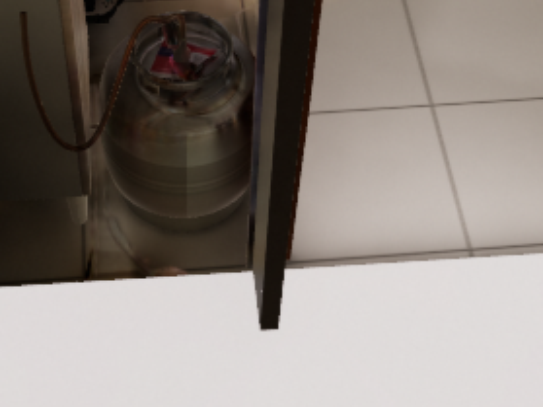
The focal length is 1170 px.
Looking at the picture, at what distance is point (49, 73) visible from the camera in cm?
219.8

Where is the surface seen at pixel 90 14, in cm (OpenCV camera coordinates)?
(-44.4, -46.3, 284.6)

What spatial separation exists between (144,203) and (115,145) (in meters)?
0.17

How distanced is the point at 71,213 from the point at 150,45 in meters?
0.44

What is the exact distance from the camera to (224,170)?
8.060 ft

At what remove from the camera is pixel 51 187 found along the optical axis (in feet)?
8.14

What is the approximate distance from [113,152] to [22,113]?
25.5cm

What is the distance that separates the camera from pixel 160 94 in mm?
2359

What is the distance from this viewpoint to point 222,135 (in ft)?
7.80

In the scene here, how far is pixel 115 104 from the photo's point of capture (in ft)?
7.81

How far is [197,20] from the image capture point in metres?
2.43

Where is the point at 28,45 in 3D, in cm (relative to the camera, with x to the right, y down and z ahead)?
(-43.9, -28.4, 208.9)

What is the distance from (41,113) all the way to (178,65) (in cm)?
32.4

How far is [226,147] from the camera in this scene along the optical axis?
7.886 feet

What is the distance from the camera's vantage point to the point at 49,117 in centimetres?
230.0

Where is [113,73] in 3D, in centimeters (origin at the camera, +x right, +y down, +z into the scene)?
(-32.7, -27.0, 240.8)
